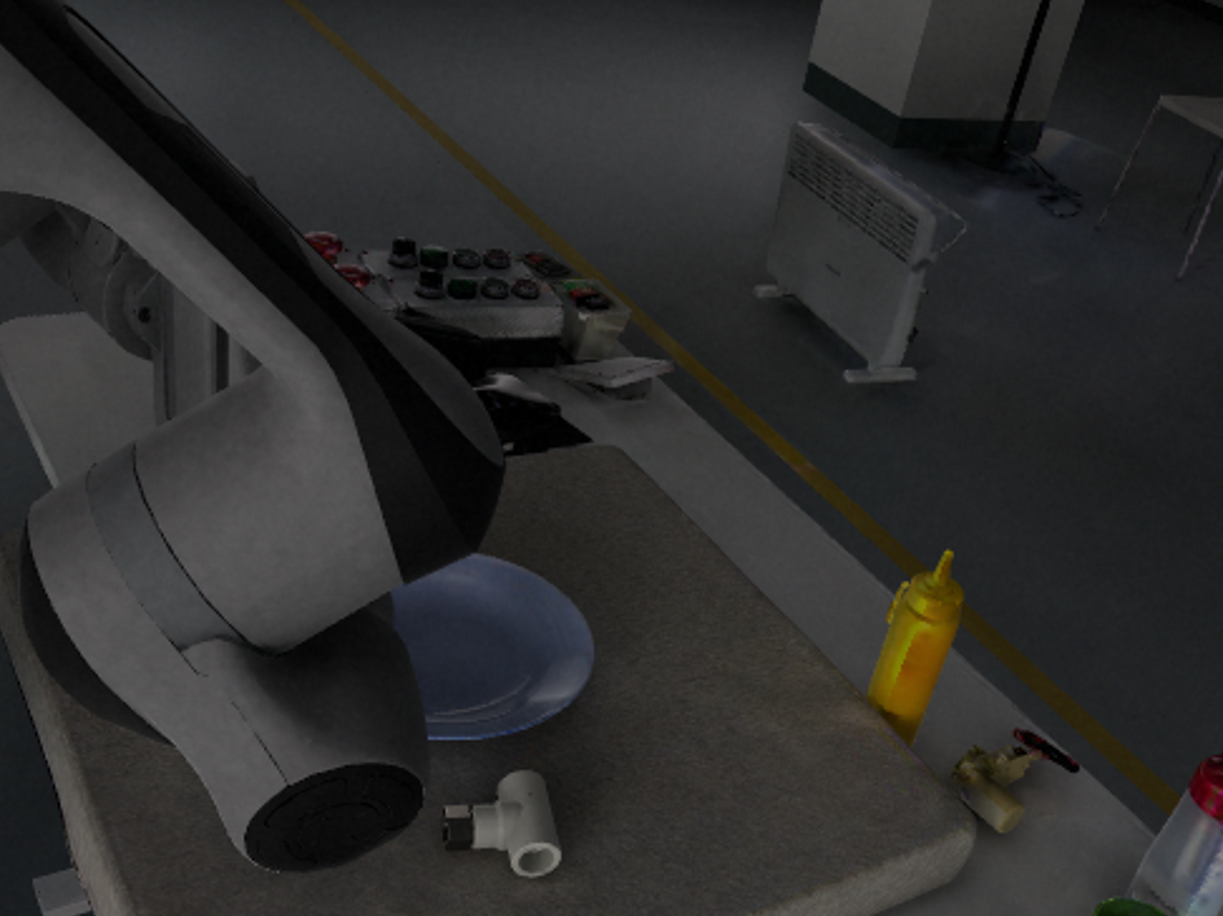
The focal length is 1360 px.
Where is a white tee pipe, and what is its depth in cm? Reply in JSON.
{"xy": [524, 809], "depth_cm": 79.9}
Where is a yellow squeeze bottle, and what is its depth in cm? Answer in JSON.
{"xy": [924, 640], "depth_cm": 95.3}
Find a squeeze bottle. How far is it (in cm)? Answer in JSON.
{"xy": [1171, 874], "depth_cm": 87.0}
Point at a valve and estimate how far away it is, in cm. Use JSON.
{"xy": [980, 773], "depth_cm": 99.0}
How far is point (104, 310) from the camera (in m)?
0.81
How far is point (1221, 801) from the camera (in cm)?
82.8
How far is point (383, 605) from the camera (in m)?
0.61
